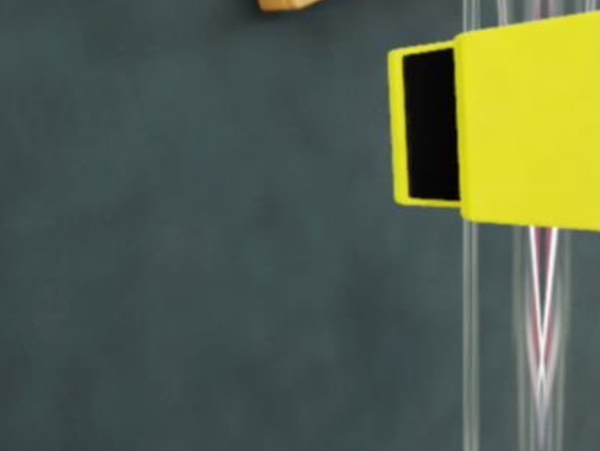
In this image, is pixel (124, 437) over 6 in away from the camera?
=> Yes.
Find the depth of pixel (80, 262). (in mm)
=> 337 mm.
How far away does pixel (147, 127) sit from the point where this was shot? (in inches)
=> 13.8 in.
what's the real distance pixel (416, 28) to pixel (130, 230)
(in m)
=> 0.143 m.
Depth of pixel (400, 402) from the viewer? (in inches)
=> 17.5 in.
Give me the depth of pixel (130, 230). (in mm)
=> 349 mm.
